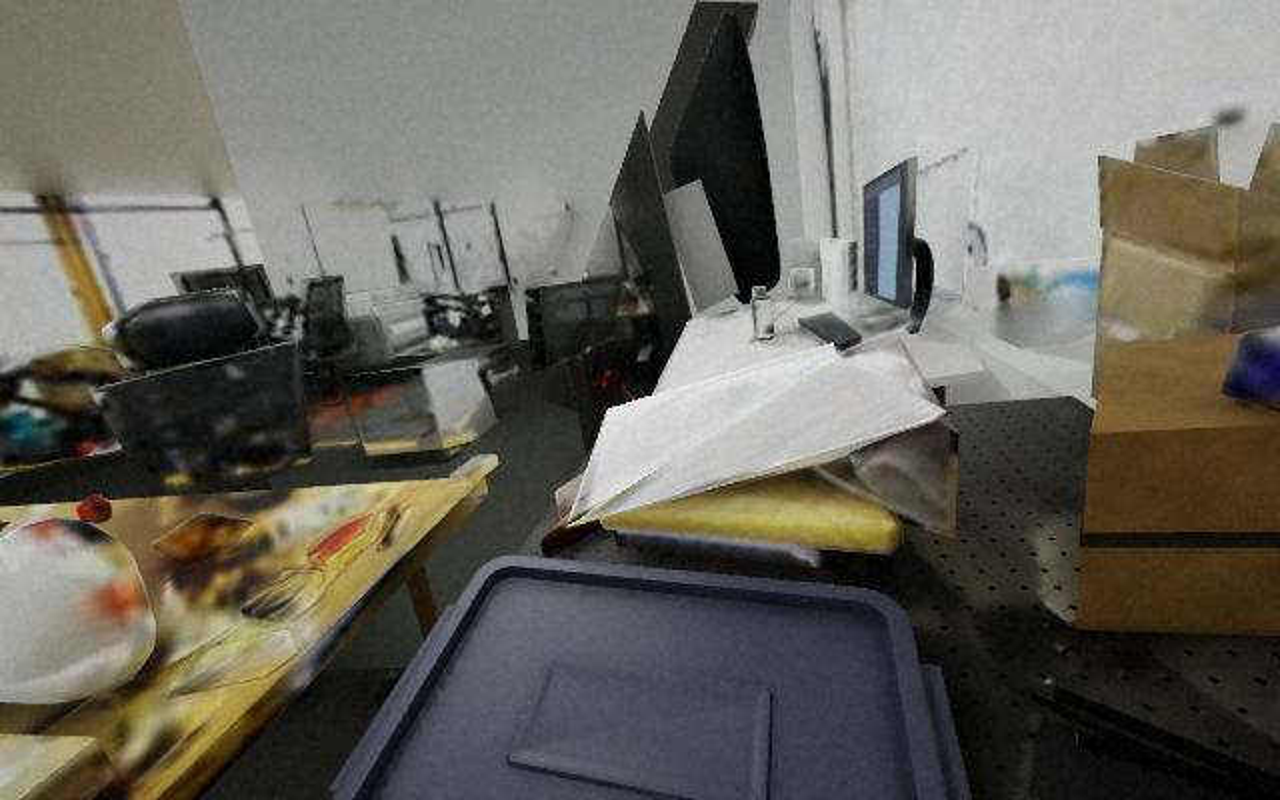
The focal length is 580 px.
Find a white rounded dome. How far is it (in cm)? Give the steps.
Pixel: (83, 647)
Endpoints: (78, 506), (78, 699)
Apparent span = 699 - 506 = 193 px
Real span: about 20.3 cm
Distance = focal length * real span / apparent span = 580 * 20.3 / 193 = 61.0 cm
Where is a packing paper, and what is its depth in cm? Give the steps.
Pixel: (649, 469)
Endpoints: (600, 430), (957, 439)
Apparent span = sqrt((957 - 600)^2 + (439 - 430)^2) = 357 px
Real span: about 33.8 cm
Distance = focal length * real span / apparent span = 580 * 33.8 / 357 = 54.9 cm
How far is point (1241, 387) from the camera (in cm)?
38.9
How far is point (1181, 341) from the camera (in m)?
0.545
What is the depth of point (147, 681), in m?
0.650
